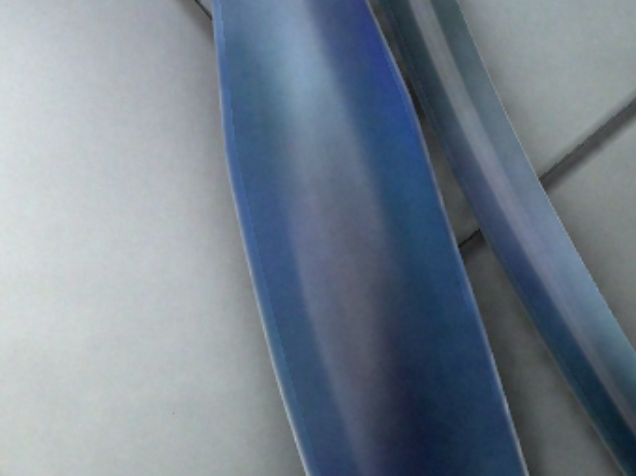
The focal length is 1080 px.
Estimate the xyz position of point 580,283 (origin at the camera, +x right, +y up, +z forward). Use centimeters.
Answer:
(2.6, -0.5, 10.8)

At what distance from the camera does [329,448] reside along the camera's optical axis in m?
0.101

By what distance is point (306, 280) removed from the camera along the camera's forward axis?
3.97 inches

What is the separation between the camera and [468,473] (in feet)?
0.328

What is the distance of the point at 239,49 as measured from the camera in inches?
4.13

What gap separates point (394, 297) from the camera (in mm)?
100

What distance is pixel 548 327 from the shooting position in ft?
0.356

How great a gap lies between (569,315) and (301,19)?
0.128 ft

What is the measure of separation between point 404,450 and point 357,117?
1.23 inches

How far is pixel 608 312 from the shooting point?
10.9 centimetres

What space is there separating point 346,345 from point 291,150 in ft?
0.062

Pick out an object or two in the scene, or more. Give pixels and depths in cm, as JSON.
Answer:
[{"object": "long thin curved stick", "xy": [635, 405], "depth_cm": 10.6}]

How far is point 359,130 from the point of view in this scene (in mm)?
102

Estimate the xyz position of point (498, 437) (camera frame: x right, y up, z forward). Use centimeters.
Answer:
(1.7, -1.9, 10.2)
